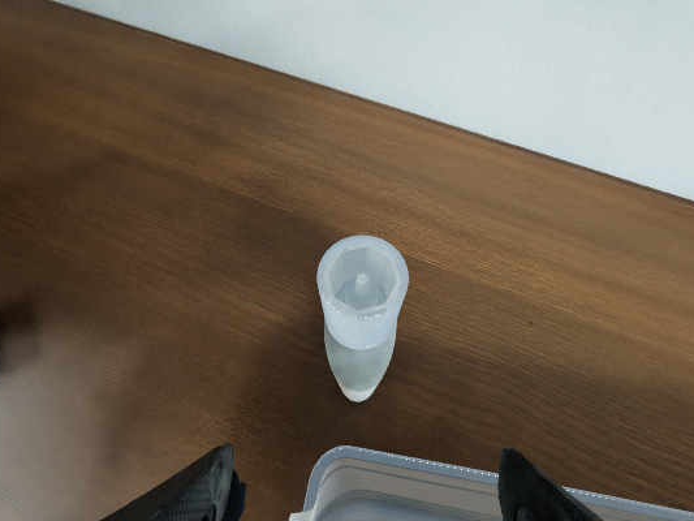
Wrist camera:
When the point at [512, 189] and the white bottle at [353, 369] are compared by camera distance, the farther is the point at [512, 189].
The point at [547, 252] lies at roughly 27.0 centimeters from the camera.
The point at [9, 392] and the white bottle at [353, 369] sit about 24.2 centimeters from each other.
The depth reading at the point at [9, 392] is 23.8 centimeters.
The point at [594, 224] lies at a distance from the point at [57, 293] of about 41.9 centimeters.
